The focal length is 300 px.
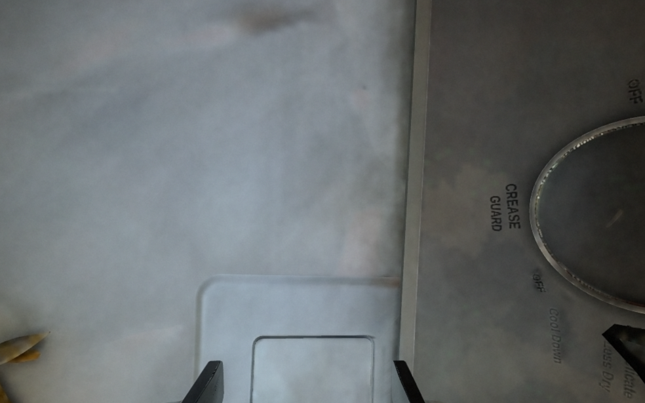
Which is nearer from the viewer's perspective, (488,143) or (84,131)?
(488,143)

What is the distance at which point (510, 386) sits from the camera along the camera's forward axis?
6.01 inches

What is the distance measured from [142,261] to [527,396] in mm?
234

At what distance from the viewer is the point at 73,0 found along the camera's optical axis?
0.198 metres

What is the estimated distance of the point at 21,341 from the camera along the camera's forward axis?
18.9 cm

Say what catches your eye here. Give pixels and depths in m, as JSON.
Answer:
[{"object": "striped cloth", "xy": [10, 349], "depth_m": 0.185}]

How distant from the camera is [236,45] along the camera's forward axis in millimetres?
209

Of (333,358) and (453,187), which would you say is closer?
(453,187)

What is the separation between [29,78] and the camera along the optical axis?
0.196m

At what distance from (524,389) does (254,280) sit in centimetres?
16.3

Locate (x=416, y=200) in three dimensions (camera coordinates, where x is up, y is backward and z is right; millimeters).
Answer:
(1, -203, 63)

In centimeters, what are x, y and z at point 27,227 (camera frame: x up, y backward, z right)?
(-1.7, -19.7, -19.3)

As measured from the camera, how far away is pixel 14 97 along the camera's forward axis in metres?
0.195

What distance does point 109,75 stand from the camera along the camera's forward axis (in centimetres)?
20.1

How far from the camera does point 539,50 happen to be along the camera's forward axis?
14.8 cm

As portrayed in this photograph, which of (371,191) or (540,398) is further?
(371,191)

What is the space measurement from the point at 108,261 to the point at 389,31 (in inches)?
10.01

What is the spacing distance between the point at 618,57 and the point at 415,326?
17.2cm
